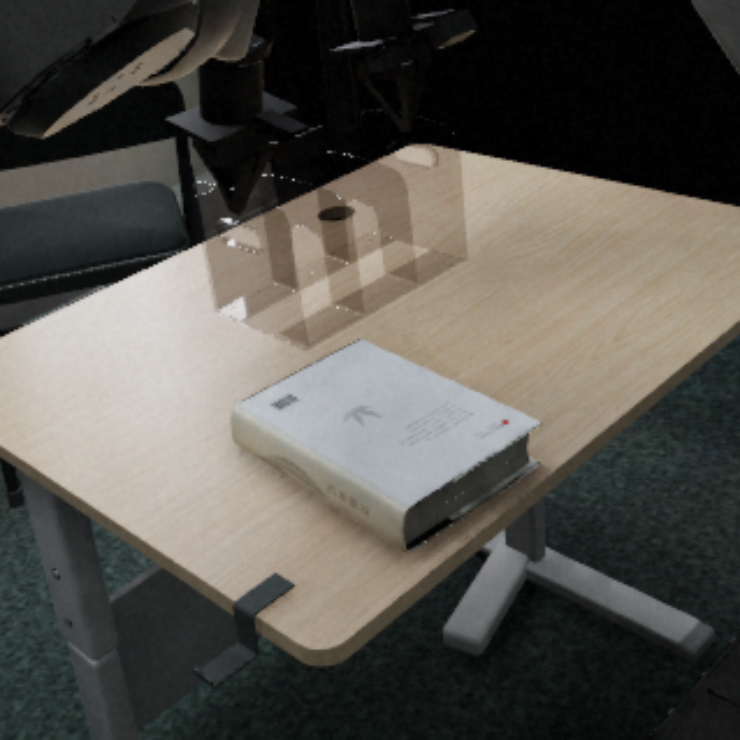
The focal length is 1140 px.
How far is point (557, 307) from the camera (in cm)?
112.9
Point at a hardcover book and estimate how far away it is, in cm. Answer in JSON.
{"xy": [367, 404], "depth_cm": 93.6}
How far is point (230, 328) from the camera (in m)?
1.18
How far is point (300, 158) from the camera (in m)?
0.95
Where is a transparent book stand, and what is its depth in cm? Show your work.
Pixel: (381, 209)
Endpoints: (209, 285), (461, 178)
Span in pixels = sqrt((461 - 209)**2 + (285 - 178)**2) = 274 px
Physical span ~ 28.3 cm
Distance = focal length * physical span / span in pixels = 1140 * 28.3 / 274 = 117.7 cm
